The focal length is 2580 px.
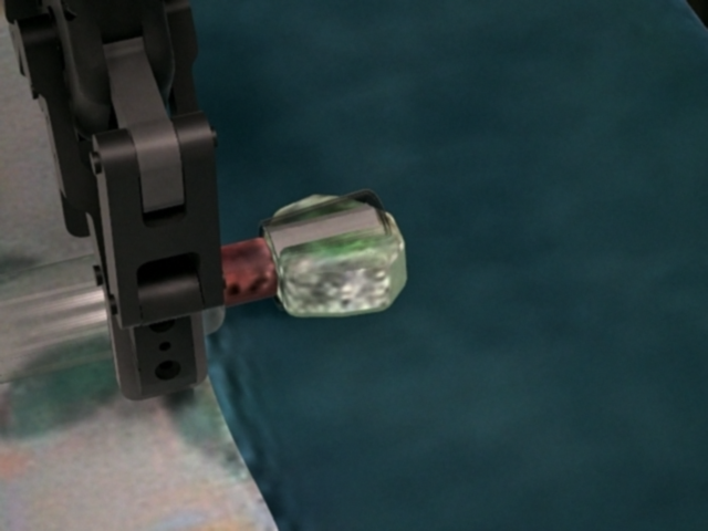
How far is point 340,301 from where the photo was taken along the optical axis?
657 millimetres

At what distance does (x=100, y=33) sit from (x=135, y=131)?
2.5 centimetres

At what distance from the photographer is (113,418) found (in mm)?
647

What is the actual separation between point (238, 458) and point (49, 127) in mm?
99

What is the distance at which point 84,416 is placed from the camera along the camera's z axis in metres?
0.648

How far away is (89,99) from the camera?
56.8 centimetres

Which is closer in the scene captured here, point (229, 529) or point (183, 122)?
point (183, 122)

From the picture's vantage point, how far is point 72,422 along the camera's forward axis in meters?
0.647

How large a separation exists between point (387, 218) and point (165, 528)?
104mm

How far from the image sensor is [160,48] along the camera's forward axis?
1.849ft

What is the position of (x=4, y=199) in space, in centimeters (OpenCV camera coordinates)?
(-9.6, -1.8, 71.2)

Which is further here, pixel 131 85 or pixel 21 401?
pixel 21 401

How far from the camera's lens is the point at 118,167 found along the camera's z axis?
1.791ft

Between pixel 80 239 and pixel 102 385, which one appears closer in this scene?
pixel 102 385

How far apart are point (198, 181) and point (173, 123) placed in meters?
0.014

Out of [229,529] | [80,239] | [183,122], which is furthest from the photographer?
[80,239]

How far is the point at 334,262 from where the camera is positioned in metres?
0.653

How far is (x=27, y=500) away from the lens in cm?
62.7

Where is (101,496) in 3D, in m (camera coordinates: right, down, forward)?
(-0.061, 0.056, 0.627)

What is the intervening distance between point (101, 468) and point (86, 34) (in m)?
0.125

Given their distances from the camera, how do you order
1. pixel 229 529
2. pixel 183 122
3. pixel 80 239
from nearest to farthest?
1. pixel 183 122
2. pixel 229 529
3. pixel 80 239

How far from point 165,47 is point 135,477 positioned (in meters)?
0.121

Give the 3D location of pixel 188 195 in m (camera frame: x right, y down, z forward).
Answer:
(-0.036, -0.015, 0.558)
